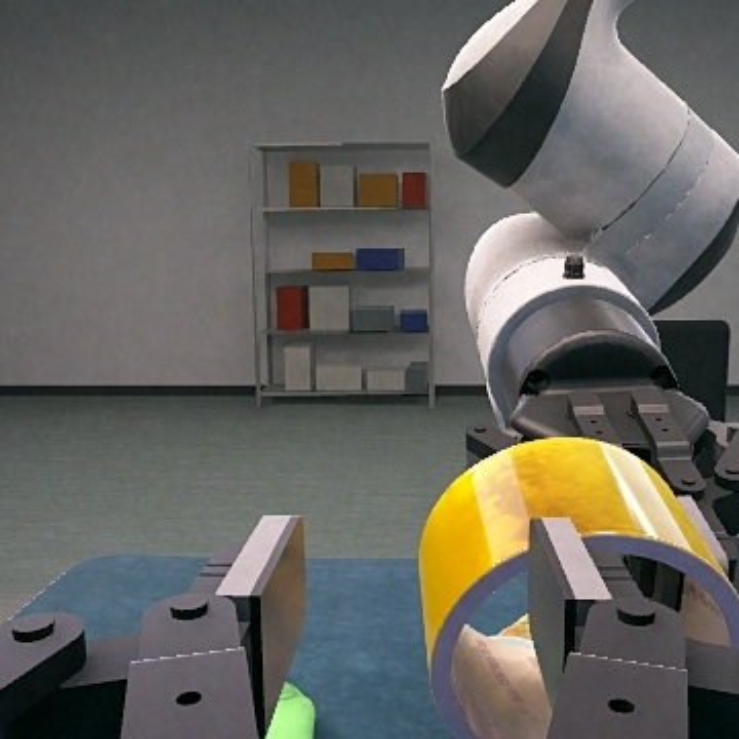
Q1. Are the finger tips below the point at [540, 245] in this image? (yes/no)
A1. yes

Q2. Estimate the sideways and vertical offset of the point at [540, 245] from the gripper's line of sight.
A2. 6.5cm right, 5.2cm up

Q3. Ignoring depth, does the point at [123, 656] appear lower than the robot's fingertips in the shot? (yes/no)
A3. yes

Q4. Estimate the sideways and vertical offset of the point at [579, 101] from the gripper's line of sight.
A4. 7.7cm right, 12.4cm up

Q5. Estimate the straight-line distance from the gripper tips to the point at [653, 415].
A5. approx. 21.1cm

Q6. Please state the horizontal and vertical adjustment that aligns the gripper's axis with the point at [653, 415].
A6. 9.2cm right, 1.2cm down

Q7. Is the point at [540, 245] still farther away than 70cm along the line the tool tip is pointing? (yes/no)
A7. no

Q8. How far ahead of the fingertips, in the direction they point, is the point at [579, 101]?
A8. approx. 29.8cm

